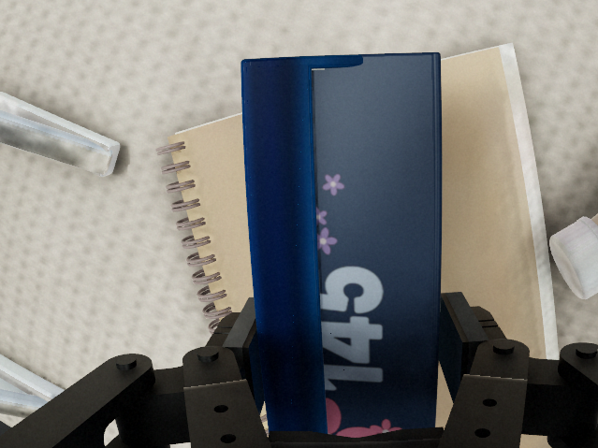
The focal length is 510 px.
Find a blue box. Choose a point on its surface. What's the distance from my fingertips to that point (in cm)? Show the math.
Where the fingertips would meet: pixel (356, 330), depth ≈ 14.9 cm
Blue box: pixel (317, 151), depth ≈ 12.0 cm
Ahead = object depth - fingertip depth = 12.0 - 14.9 = -2.9 cm
Right of the fingertips ≈ -0.9 cm
Down from the fingertips ≈ -5.2 cm
Total distance = sqrt(ahead^2 + right^2 + down^2) = sqrt((-2.9)^2 + (-0.9)^2 + (-5.2)^2) = 6.0 cm
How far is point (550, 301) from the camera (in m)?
0.215
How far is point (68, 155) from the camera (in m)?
0.191
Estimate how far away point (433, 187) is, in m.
0.116
